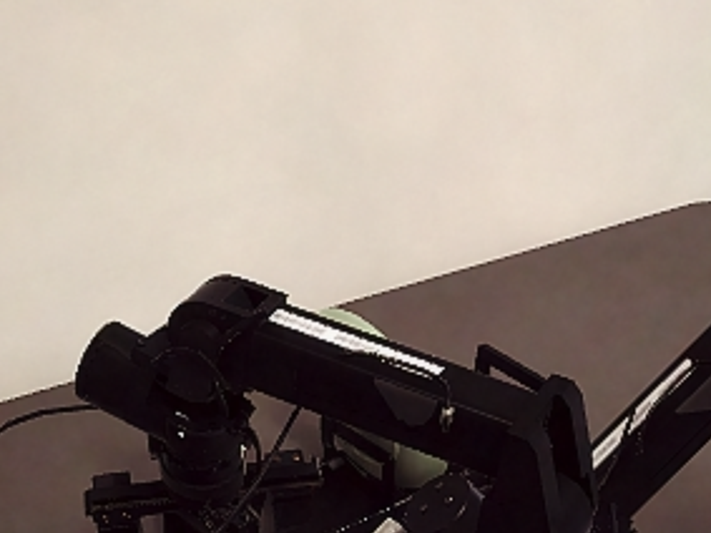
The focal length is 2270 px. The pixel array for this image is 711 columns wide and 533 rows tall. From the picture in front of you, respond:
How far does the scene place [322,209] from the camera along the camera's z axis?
248.0 cm

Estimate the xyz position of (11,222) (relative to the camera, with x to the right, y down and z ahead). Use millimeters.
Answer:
(-342, -44, 2266)

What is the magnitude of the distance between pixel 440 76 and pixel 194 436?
39.94 inches

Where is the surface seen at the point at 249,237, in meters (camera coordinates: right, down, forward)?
(-0.113, -0.031, 2.440)

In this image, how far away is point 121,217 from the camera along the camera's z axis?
7.668 feet

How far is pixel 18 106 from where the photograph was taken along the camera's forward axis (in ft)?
7.274

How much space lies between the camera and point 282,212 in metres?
2.450

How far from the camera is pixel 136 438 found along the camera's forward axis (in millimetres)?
2282

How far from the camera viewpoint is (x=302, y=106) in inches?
94.79

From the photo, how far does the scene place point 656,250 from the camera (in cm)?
267.6

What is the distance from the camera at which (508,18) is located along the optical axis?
2.516m

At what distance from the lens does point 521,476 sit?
4.708 feet

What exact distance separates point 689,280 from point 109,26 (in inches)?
30.36

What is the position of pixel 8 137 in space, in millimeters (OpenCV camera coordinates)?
(-338, -126, 2225)

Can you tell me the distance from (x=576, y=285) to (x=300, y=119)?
1.317ft
